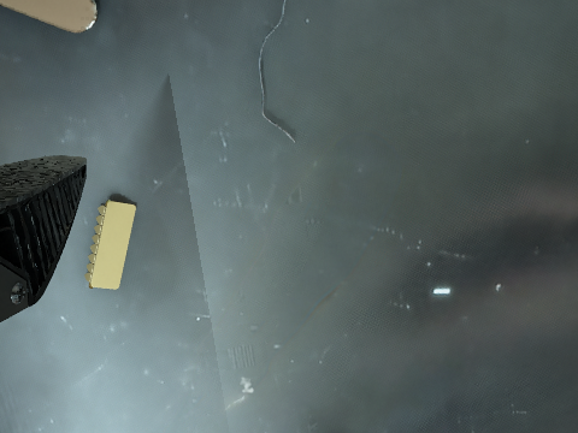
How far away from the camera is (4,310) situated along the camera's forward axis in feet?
0.48

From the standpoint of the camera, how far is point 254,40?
0.25 meters

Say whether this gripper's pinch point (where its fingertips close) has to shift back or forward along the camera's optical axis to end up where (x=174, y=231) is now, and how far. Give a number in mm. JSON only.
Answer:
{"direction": "forward", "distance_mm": 62}

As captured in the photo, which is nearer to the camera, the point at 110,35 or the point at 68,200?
the point at 68,200

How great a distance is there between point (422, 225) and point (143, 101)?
116 millimetres

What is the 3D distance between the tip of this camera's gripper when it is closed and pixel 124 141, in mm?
56

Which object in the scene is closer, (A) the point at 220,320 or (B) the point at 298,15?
(B) the point at 298,15

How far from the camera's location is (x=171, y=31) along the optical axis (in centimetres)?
24.4

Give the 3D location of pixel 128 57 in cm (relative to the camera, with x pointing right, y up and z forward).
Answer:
(-5.7, 5.7, 24.5)

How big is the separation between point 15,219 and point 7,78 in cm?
11.2

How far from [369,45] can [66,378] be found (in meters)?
0.17

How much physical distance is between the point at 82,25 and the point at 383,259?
5.54 inches

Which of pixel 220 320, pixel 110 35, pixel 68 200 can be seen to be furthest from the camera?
pixel 220 320

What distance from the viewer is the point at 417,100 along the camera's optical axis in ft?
0.84

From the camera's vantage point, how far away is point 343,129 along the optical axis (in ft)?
0.84

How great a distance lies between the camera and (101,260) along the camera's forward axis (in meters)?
0.26

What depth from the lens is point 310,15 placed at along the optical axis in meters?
0.25

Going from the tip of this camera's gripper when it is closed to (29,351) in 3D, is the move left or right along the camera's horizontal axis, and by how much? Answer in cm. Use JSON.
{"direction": "left", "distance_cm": 3.9}

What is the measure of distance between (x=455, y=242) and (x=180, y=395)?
127 millimetres

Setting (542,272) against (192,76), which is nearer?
(192,76)

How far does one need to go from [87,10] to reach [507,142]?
0.534 ft

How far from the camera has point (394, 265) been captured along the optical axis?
27.1 centimetres

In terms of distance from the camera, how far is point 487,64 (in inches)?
10.07

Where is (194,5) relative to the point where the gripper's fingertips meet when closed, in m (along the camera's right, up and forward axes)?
(0.027, 0.028, 0.044)

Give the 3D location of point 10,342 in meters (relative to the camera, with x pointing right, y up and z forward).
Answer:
(-0.107, -0.048, 0.264)

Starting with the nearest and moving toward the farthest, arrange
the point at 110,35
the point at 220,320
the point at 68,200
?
the point at 68,200 < the point at 110,35 < the point at 220,320

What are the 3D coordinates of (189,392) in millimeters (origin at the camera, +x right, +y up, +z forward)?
(-40, -71, 275)
